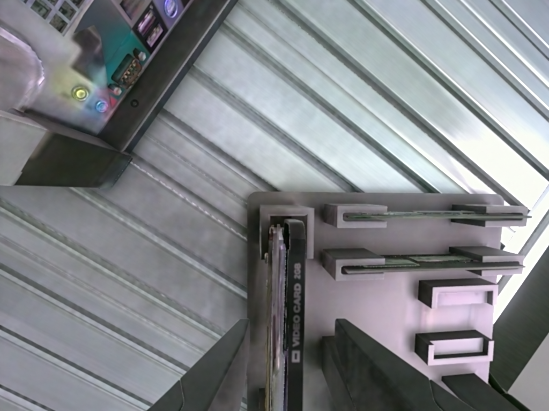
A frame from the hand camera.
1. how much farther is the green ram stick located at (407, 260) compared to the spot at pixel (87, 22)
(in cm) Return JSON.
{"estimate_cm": 6}
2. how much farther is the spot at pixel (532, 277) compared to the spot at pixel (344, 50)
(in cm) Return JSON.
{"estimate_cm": 101}
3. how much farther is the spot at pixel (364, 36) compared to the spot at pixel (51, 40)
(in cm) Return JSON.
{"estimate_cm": 7}
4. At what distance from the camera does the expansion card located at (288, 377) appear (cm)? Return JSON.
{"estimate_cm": 7}
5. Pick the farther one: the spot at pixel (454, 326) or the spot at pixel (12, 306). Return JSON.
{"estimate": "spot at pixel (454, 326)"}
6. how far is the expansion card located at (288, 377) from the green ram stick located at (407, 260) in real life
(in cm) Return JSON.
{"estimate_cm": 12}
